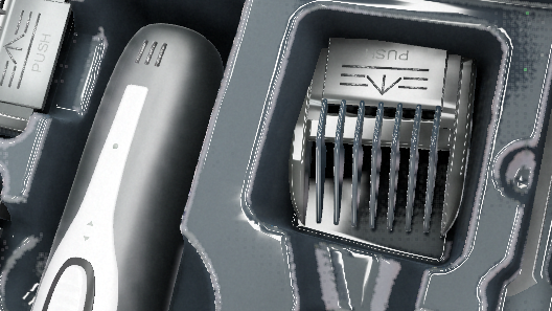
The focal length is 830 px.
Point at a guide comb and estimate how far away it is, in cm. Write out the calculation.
Position in the image: (370, 63)
Edge pixels: (373, 228), (389, 42)
Size in the image = sqrt((389 - 373)^2 + (228 - 42)^2) = 187 px
Physical size ≈ 5.1 cm
Distance = focal length * physical size / size in the image = 830 * 5.1 / 187 = 22.6 cm
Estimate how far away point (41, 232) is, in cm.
23.1
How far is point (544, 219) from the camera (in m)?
0.202
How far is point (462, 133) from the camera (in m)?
0.216
